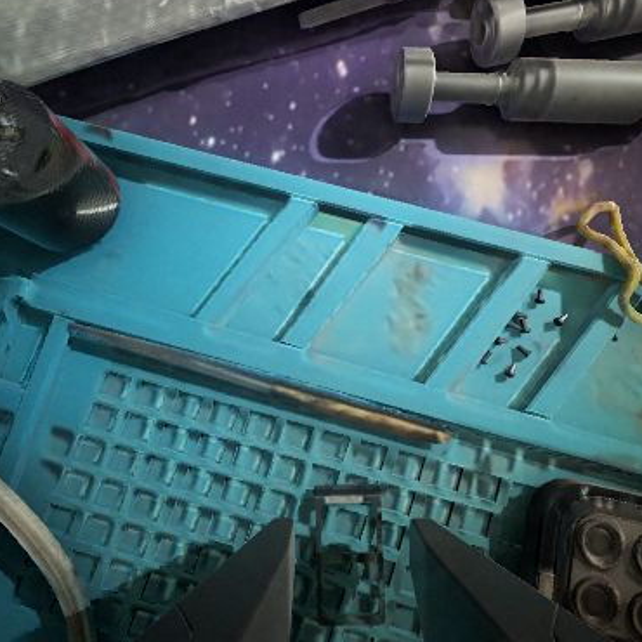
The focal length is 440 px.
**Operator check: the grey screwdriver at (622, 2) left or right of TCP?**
Right

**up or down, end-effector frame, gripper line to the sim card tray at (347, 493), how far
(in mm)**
6 millimetres up

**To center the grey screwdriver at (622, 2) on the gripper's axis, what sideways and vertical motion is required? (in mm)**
71 millimetres to the right; 126 millimetres up

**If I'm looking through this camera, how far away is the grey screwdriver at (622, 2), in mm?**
About 113 millimetres

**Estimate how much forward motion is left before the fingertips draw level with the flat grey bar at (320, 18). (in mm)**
About 43 millimetres

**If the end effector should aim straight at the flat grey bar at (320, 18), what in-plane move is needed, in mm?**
7 millimetres to the left; 129 millimetres up

